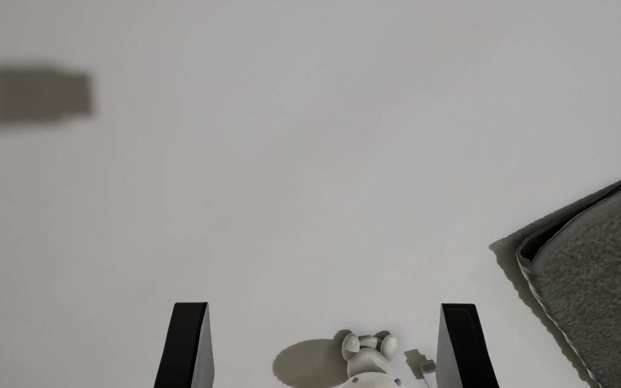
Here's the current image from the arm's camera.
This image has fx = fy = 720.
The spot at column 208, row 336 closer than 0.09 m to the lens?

Nope.

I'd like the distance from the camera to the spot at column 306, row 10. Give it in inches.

Around 11.7 in.

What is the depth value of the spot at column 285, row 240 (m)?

Around 0.369 m.

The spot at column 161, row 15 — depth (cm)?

Around 29.6 cm.

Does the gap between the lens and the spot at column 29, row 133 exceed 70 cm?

Nope.

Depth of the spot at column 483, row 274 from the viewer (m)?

Around 0.388 m.

